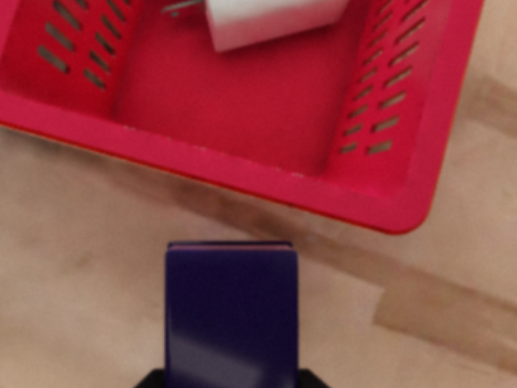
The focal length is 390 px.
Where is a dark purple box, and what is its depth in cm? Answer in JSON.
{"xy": [251, 338], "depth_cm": 8.8}
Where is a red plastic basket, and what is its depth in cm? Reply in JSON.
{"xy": [241, 122], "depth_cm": 14.6}
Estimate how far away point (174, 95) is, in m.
0.147
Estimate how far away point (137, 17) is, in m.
0.147
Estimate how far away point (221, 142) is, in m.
0.145
